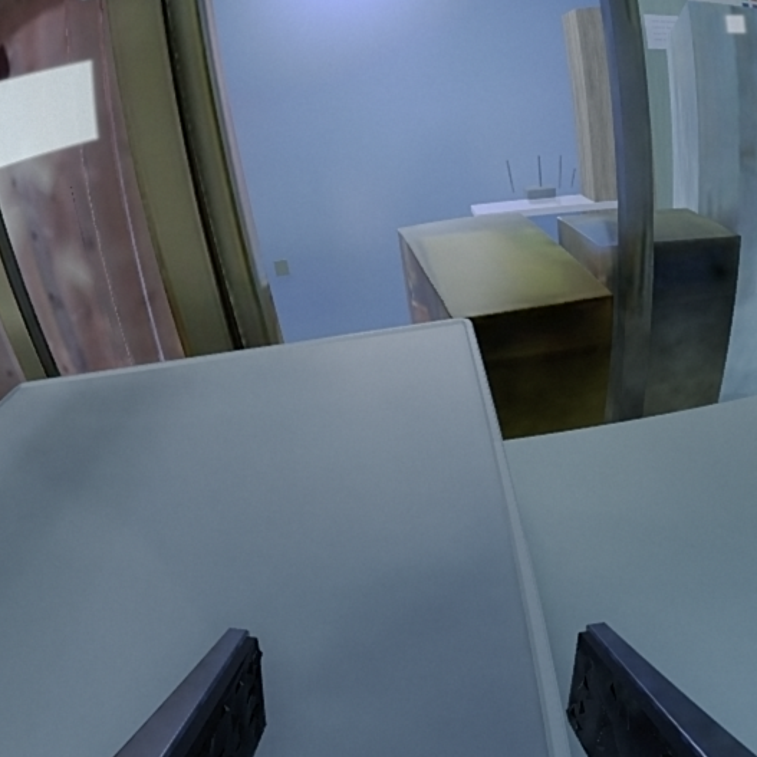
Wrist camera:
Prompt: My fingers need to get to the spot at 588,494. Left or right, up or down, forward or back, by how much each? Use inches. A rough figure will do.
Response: The move that takes the tool tip to the spot at 588,494, in its own frame, is 3 in to the right, 1 in up and 5 in forward.

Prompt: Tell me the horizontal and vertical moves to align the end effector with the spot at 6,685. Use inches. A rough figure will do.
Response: Before approaching the spot at 6,685, the arm must first move 4 in to the left and 1 in down.

